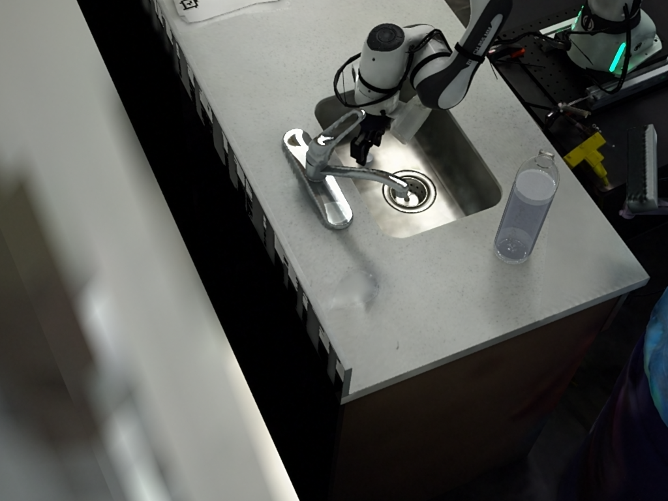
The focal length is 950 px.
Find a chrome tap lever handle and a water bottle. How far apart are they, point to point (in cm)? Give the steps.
Chrome tap lever handle: pixel (314, 156), depth ≈ 177.7 cm
Water bottle: pixel (531, 186), depth ≈ 157.7 cm
Difference in the image plane ≈ 37.1 cm
Depth difference = 177.7 − 157.7 = 20.0 cm
Distance = √(difference in the image plane² + depth difference²) = √(37.1² + 20.0²) = 42.1 cm
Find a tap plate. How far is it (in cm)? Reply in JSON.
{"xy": [323, 192], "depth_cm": 181.9}
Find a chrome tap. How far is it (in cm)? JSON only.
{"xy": [316, 175], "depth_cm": 181.5}
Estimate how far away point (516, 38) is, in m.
1.857
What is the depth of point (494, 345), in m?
1.733
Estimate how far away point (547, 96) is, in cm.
220.2
